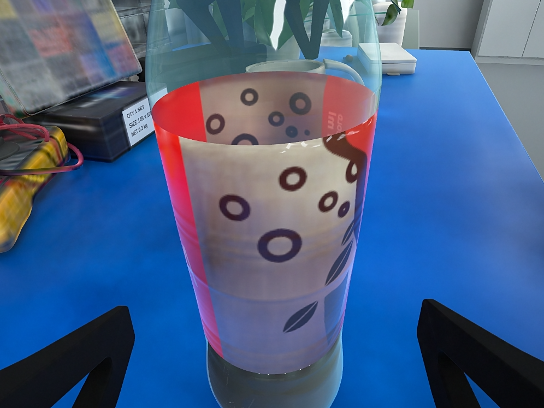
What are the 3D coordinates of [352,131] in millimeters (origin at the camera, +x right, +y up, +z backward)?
(19, 17, -85)

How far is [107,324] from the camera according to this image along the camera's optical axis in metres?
0.098

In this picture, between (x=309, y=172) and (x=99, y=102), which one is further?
(x=99, y=102)

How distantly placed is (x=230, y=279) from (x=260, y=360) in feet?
0.130

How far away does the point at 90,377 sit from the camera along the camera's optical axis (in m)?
0.099

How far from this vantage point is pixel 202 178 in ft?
0.287

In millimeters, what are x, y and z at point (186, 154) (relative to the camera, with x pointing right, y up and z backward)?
(-20, 12, -86)

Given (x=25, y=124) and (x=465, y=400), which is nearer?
(x=465, y=400)

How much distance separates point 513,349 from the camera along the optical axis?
0.243 ft

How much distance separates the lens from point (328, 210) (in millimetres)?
93

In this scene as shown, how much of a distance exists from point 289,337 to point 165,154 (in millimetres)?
71

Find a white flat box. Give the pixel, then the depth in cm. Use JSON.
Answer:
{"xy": [392, 68], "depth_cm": 68.7}

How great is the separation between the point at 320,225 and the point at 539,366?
0.172 feet

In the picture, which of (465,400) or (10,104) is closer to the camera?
(465,400)

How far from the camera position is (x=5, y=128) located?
1.107 ft

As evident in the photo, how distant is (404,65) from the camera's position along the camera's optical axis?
0.683 metres

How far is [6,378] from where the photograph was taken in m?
0.070

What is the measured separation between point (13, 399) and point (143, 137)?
1.362ft
